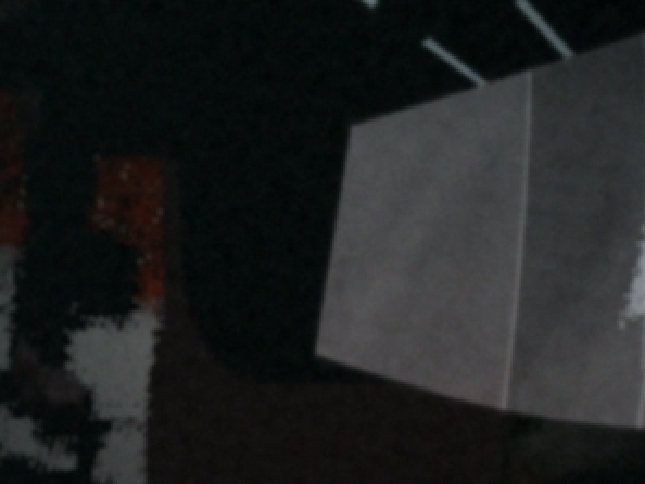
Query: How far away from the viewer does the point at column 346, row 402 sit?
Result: The camera is 3 cm from the point at column 346, row 402.
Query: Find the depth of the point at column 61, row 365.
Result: The camera is 3 cm from the point at column 61, row 365.
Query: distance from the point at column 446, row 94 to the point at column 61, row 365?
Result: That's roughly 1 cm.
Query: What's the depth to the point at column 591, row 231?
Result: Close to 3 cm.
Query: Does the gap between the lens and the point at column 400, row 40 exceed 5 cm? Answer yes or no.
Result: No.
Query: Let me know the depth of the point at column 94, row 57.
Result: It's 3 cm away.
